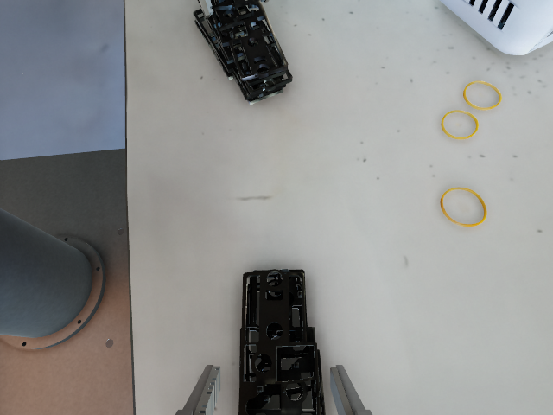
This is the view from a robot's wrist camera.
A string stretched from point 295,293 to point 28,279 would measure 41.4 cm.
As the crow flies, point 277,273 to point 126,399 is 46.1 cm.
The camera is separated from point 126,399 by 53.5 cm.
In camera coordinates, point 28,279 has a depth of 45.5 cm.
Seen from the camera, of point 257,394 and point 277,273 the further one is point 277,273.
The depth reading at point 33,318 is 49.5 cm.
